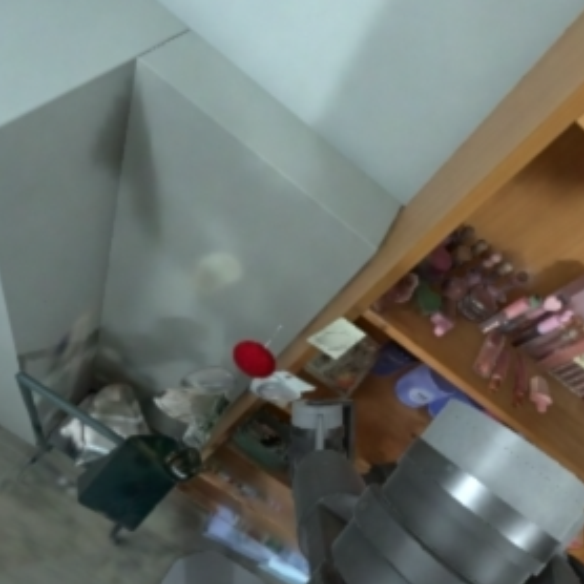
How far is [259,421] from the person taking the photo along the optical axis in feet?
4.040

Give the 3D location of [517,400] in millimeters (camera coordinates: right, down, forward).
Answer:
(370, 196, 684)

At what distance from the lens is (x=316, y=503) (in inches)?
13.89

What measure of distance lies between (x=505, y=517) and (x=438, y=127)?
0.724m

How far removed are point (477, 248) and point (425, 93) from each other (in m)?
0.266

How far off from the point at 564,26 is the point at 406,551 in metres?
0.728

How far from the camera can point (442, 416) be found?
252mm

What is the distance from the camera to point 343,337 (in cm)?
72.6

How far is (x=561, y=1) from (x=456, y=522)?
2.323 feet

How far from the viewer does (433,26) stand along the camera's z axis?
737mm

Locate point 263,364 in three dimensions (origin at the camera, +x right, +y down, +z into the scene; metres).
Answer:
(-0.051, 0.160, 0.800)

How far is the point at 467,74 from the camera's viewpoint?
29.51 inches

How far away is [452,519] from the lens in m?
0.206

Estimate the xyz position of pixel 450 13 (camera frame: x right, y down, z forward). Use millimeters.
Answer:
(228, -365, 720)

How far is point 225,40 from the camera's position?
890mm

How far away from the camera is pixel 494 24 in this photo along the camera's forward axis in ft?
2.307
